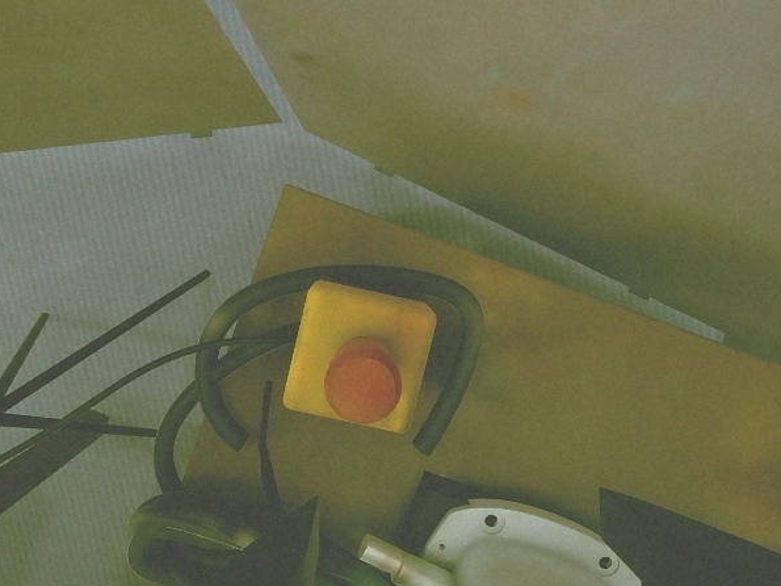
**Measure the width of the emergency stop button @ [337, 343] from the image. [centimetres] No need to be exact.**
7

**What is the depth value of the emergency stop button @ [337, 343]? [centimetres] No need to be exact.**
25

